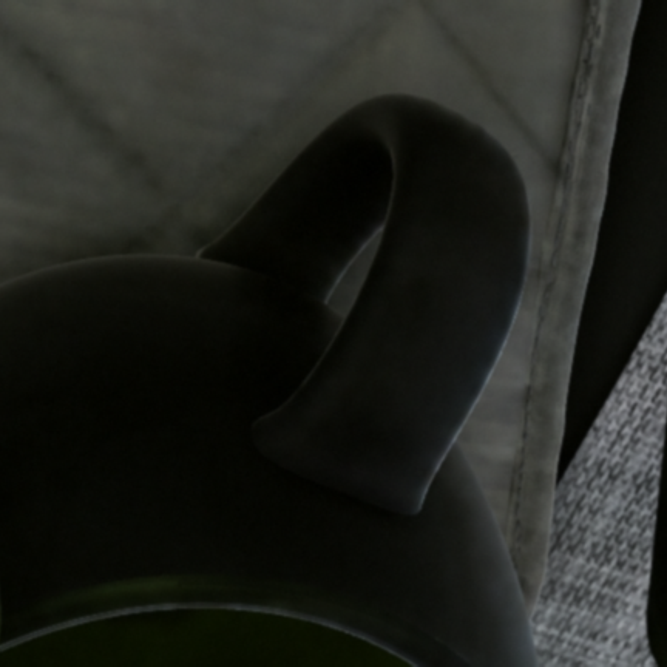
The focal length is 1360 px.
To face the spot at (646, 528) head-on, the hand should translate 74 millimeters to the right and 95 millimeters down.
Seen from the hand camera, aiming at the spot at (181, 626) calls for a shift down.
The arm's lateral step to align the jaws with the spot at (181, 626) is 20 millimeters to the left.
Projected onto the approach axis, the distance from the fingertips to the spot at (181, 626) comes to 134 millimeters.
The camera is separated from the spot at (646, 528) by 278 millimeters.
